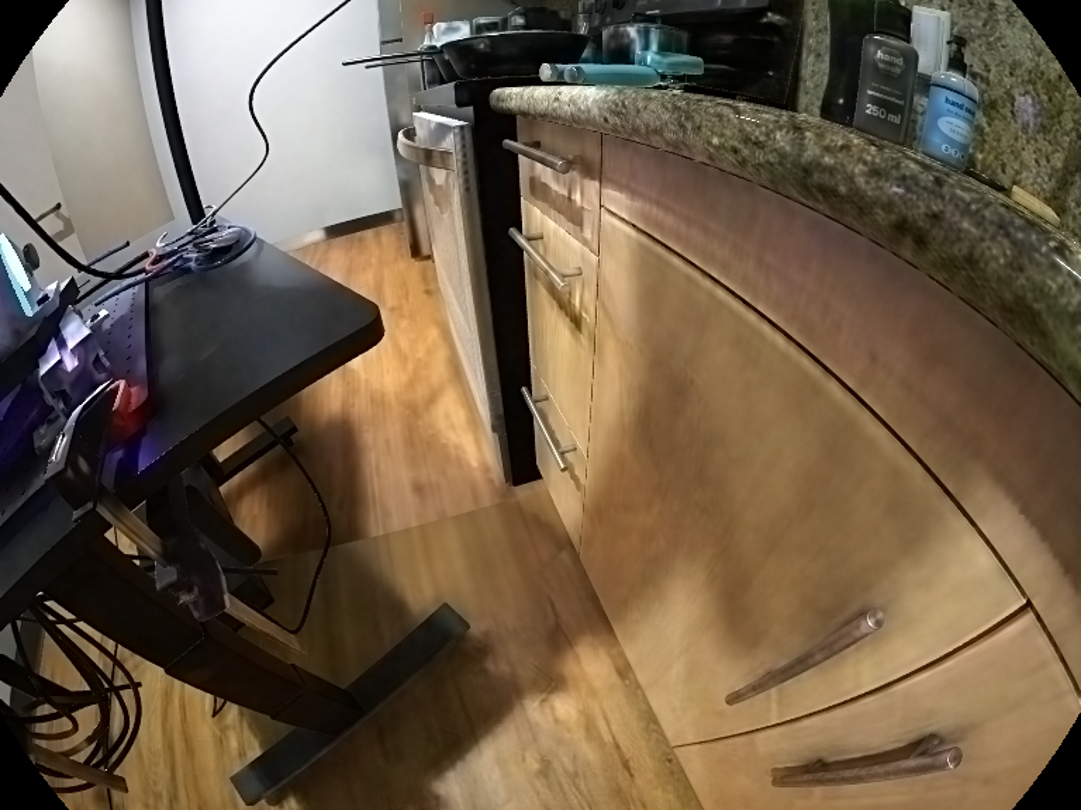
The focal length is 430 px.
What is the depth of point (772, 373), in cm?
21.6
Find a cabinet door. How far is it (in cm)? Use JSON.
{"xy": [760, 518], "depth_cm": 25.2}
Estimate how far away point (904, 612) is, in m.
0.14
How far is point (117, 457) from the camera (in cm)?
15.4
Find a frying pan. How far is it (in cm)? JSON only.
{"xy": [518, 44], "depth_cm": 49.4}
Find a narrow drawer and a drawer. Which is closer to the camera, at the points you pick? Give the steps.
Narrow drawer: at (569, 484), depth ≈ 72.7 cm
Drawer: at (551, 252), depth ≈ 51.4 cm
Compare the depths: 51.4 < 72.7
Answer: drawer
